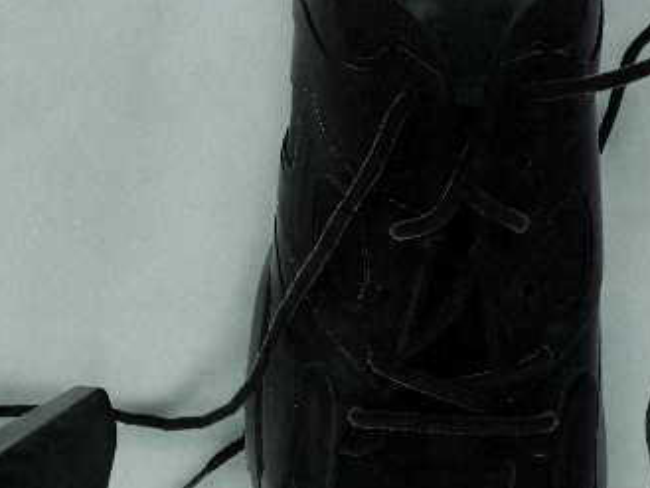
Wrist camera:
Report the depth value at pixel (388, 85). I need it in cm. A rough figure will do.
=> 21 centimetres
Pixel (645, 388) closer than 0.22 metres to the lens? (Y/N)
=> N
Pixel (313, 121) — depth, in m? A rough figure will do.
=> 0.23 metres
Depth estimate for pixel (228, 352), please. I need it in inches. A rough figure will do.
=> 12 inches
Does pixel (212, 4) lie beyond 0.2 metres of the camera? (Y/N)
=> Y
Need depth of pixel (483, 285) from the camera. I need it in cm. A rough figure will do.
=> 21 centimetres
